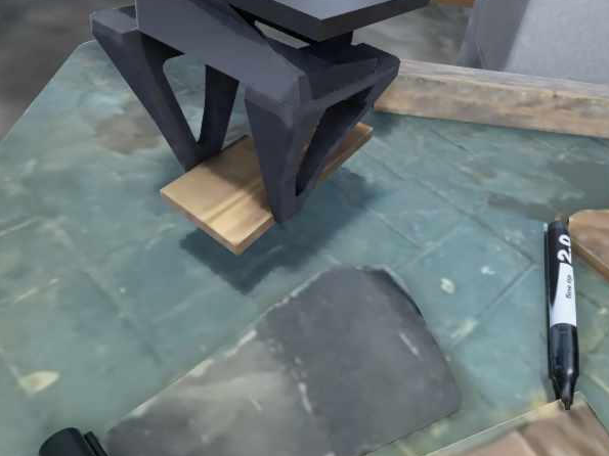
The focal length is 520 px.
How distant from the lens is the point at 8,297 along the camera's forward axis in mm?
247

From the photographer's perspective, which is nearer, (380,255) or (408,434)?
(408,434)

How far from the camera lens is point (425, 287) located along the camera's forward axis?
262 mm

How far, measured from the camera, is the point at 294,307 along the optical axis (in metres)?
0.246

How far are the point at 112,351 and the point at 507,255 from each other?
8.00 inches

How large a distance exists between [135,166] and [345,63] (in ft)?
0.625

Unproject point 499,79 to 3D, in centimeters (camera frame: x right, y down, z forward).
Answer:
(14.8, -11.2, 37.3)

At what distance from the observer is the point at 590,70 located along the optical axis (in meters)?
0.453

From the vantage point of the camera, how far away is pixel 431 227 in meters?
0.292

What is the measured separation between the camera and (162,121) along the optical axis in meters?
0.211

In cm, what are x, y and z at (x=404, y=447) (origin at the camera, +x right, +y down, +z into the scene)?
(4.0, 8.7, 20.6)

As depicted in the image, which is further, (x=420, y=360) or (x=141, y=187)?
(x=141, y=187)

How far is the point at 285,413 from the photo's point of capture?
0.212 meters

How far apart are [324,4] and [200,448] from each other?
0.530ft

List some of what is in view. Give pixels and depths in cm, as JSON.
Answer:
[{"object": "black white marker pen", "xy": [562, 257], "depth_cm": 26.4}]

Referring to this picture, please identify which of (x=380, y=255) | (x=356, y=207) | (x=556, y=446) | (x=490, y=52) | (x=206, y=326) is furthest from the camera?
(x=490, y=52)

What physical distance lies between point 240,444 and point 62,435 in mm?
61

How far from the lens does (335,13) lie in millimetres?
135
